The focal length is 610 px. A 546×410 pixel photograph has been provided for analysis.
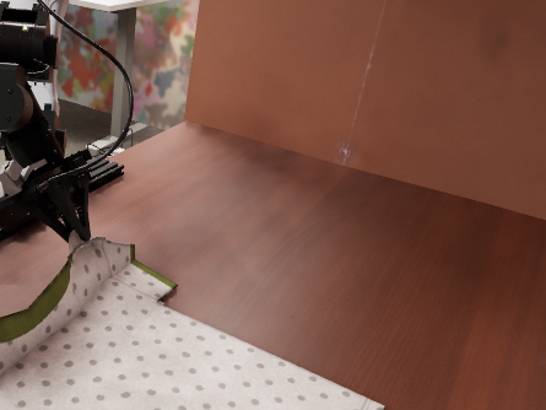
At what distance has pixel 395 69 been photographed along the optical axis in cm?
120.7

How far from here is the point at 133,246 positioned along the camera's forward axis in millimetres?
818

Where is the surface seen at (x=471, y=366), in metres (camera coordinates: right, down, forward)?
(0.219, 0.187, 0.786)

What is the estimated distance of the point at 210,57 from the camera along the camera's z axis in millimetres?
1327

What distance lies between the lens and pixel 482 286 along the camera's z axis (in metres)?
0.961

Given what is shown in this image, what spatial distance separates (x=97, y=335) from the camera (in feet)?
2.206

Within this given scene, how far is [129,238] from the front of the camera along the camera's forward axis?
889 millimetres

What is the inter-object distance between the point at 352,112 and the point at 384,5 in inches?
7.99

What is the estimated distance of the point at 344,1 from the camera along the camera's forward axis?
3.919 ft

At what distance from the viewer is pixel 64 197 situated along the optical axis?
66.9 centimetres

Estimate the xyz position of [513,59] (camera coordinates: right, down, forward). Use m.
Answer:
(0.387, -0.245, 1.147)

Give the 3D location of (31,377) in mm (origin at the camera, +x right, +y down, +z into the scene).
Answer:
(-247, 179, 593)

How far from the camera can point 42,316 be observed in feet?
2.087
